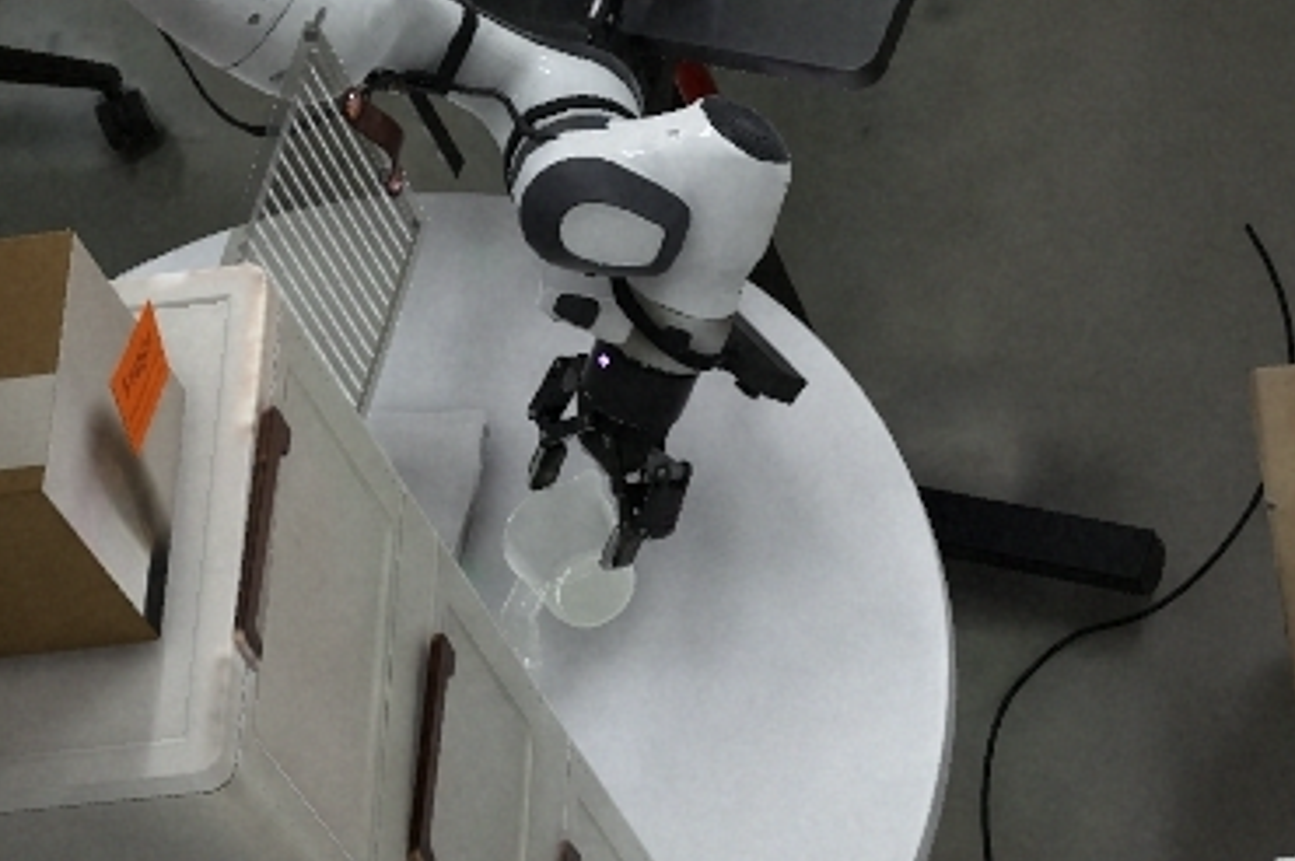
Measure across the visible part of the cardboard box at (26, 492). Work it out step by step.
Real size ≈ 21.3 cm
Edge pixels: (26, 234), (26, 653)
Apparent size = 653 − 234 = 419 px
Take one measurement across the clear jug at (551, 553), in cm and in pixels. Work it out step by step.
Real size ≈ 9.9 cm
Edge pixels: (530, 497), (579, 626)
Apparent size = √((579 − 530)² + (626 − 497)²) = 138 px
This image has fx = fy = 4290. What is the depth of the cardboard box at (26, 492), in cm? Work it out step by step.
Distance from the camera = focal length × real size ÷ apparent size = 4290 × 21.3 ÷ 419 = 218.1 cm
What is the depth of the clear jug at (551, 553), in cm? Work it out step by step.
Distance from the camera = focal length × real size ÷ apparent size = 4290 × 9.9 ÷ 138 = 307.8 cm
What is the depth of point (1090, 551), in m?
3.75
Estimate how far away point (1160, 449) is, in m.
3.90
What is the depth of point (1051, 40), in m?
4.16
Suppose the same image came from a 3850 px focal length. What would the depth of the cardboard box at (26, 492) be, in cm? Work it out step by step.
Distance from the camera = focal length × real size ÷ apparent size = 3850 × 21.3 ÷ 419 = 195.7 cm
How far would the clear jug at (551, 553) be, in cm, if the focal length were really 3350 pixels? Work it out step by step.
Distance from the camera = focal length × real size ÷ apparent size = 3350 × 9.9 ÷ 138 = 240.3 cm
